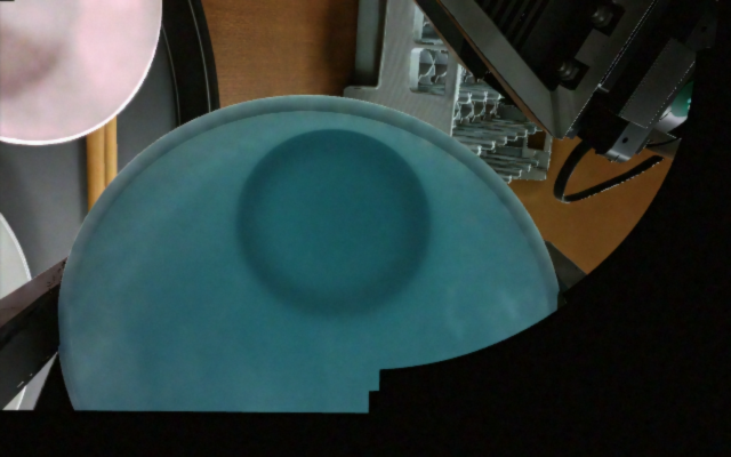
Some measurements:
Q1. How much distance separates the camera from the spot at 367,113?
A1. Around 0.082 metres.

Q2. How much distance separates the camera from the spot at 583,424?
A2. Around 0.018 metres.

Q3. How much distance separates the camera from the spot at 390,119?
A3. Around 0.082 metres.

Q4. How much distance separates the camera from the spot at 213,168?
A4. Around 0.122 metres.

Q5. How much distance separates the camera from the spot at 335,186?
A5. Around 0.169 metres.

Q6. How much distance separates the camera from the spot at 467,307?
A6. Around 0.131 metres.

